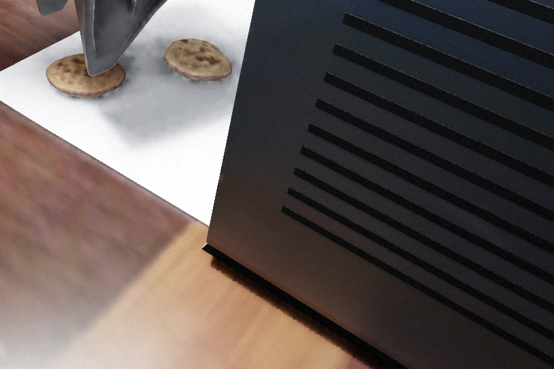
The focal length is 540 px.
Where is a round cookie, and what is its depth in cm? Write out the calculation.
Position in the image: (198, 60)
Edges: (164, 52), (231, 67)
Size in pixels = √((231 - 164)² + (67 - 52)²) = 69 px
Actual size ≈ 4.0 cm
Depth = focal length · actual size / size in pixels = 540 · 4.0 / 69 = 31.3 cm
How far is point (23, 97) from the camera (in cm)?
27.6
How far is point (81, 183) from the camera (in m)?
0.242
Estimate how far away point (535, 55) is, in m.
0.115
